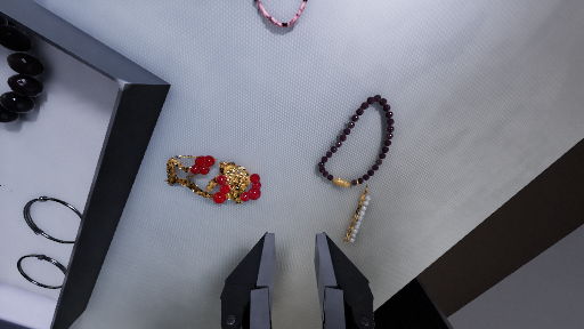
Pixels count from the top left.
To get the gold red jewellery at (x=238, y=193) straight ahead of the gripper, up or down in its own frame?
up

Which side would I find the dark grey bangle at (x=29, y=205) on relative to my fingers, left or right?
left

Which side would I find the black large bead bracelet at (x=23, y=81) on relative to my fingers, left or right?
left

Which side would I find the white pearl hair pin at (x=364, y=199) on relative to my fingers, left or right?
right

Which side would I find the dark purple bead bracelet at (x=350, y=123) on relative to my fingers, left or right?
right

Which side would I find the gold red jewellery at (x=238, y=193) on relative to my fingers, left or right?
left

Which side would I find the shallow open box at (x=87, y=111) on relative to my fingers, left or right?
left

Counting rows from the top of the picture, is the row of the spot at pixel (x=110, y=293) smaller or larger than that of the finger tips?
larger

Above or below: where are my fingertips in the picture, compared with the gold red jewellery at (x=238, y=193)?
below

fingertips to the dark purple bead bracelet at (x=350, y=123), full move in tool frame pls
4.1 cm to the right / 7.8 cm up / 4.4 cm forward

